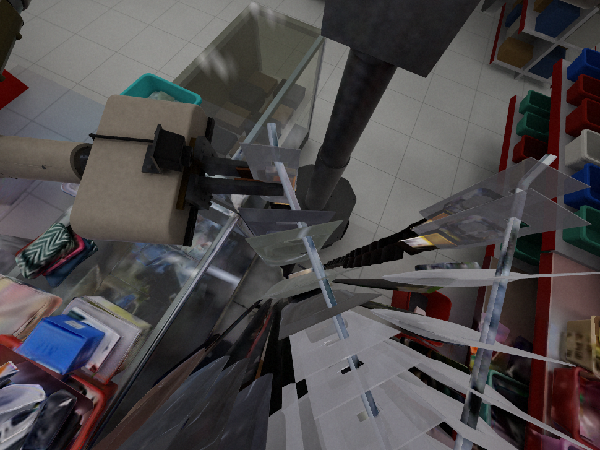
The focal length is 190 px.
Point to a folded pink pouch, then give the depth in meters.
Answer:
[82,245], 0.656 meters

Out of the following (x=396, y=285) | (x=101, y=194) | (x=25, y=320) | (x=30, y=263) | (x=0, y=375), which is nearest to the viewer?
(x=101, y=194)

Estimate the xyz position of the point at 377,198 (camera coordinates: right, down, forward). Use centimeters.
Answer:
(77.8, -27.8, 192.0)

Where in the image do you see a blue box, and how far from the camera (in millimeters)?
(72, 340), 488 millimeters

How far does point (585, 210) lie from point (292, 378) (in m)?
1.750

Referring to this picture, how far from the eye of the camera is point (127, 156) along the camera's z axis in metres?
0.168

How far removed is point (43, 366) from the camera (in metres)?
0.490

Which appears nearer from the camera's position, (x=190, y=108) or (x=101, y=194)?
(x=101, y=194)

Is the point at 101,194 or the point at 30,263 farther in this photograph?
the point at 30,263

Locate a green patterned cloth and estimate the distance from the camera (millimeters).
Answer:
(62, 241), 622 millimeters

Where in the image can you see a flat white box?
[106, 346]

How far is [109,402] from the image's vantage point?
563 mm

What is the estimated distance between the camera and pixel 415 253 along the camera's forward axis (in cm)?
30.5

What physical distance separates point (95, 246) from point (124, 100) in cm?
81.6

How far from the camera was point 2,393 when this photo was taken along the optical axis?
0.454 metres

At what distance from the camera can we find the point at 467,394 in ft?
0.432

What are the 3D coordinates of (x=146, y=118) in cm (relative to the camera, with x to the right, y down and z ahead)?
(-15.0, -10.4, 17.6)

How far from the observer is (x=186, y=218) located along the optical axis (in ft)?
0.616

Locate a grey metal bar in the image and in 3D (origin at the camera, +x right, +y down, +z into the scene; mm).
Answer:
(491, 336), at (139, 81, 139)

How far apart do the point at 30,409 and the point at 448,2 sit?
129.4cm

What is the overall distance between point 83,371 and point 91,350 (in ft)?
0.244

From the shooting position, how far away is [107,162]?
6.53 inches
